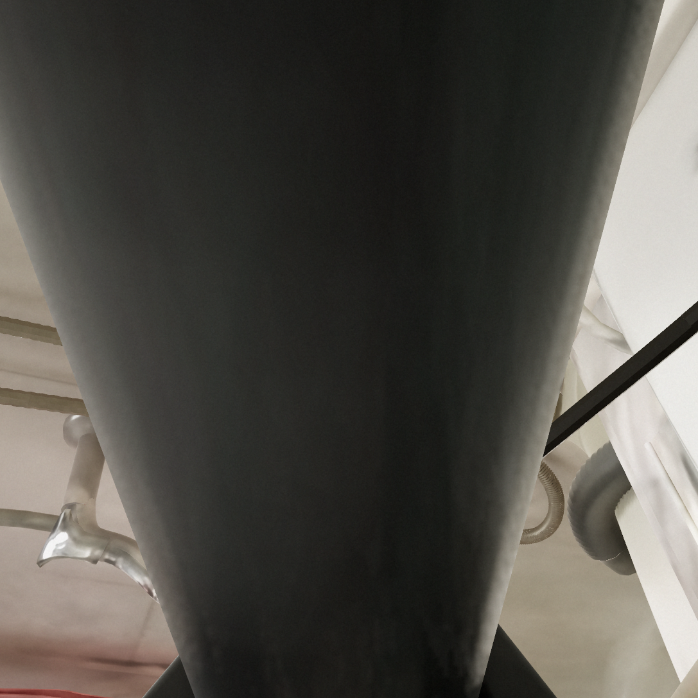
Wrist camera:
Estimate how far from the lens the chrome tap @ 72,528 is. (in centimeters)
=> approx. 64.9 centimeters
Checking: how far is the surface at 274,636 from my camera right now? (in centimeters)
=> approx. 4.4 centimeters
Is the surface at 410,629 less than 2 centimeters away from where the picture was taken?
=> nope
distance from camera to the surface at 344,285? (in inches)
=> approx. 1.0 inches
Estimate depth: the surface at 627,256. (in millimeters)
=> approx. 327 millimeters
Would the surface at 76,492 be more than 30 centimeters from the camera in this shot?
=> yep
